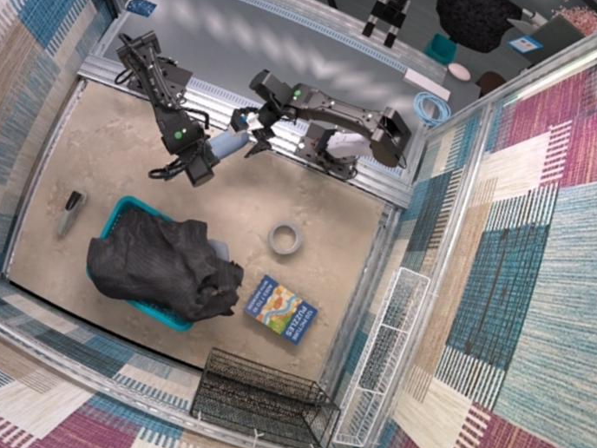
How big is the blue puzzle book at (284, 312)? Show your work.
Real size ≈ 19.5 cm
Edge pixels: (253, 291), (307, 328)
Size in the image = √((307 − 253)² + (328 − 291)²) = 65 px
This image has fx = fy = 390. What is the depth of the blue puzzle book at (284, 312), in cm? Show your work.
Depth = focal length × real size / size in the image = 390 × 19.5 / 65 = 117.0 cm
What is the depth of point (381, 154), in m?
0.877
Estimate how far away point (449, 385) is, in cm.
69.9
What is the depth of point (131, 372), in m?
0.904
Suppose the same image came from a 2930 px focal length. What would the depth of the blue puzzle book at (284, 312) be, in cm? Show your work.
Depth = focal length × real size / size in the image = 2930 × 19.5 / 65 = 879.0 cm
